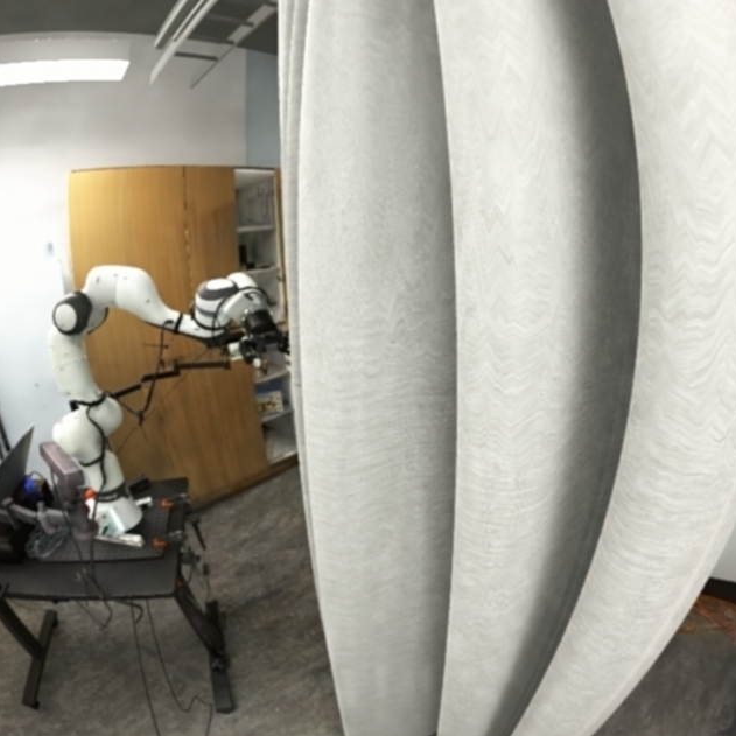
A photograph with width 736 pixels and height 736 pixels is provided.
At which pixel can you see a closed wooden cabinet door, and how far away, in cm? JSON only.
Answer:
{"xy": [205, 187], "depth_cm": 194.3}

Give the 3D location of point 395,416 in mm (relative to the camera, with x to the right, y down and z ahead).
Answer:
(39, 69, 547)

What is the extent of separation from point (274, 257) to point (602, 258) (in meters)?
2.429

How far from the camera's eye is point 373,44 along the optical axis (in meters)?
0.391

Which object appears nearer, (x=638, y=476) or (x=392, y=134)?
(x=638, y=476)

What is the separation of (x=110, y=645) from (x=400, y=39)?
7.766 feet

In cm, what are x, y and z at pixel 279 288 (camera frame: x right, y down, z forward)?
(-59.6, -52.3, 252.9)

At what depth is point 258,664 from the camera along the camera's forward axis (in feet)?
4.283

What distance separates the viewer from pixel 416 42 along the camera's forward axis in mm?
412

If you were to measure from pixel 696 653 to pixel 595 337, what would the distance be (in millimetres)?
1797

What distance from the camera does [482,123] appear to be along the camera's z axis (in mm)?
265

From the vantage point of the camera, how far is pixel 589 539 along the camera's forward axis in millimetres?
546

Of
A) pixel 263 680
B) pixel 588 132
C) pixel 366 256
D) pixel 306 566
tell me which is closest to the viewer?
pixel 588 132

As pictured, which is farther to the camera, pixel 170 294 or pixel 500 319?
pixel 170 294

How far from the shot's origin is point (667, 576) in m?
0.244

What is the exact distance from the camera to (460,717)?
528mm

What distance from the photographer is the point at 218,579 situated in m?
1.791

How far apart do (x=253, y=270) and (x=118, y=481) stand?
1700 millimetres
